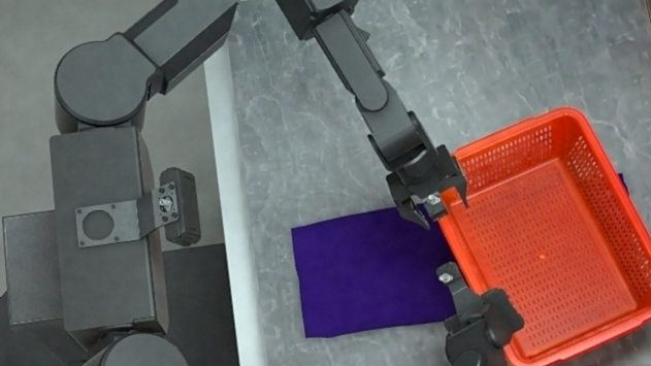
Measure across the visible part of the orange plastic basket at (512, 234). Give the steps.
True span: about 36.5 cm
Edge pixels: (495, 132), (602, 345)
Span in the image = sqrt((602 - 495)^2 + (345 - 132)^2) = 238 px
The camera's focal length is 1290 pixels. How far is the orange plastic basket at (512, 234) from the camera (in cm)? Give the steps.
Distance from the camera = focal length * true span / span in the image = 1290 * 36.5 / 238 = 197.8 cm
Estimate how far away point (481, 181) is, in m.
2.05
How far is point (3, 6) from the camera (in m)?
3.08
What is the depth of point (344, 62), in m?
1.81
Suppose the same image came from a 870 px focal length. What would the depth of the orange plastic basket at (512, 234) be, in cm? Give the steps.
Distance from the camera = focal length * true span / span in the image = 870 * 36.5 / 238 = 133.4 cm
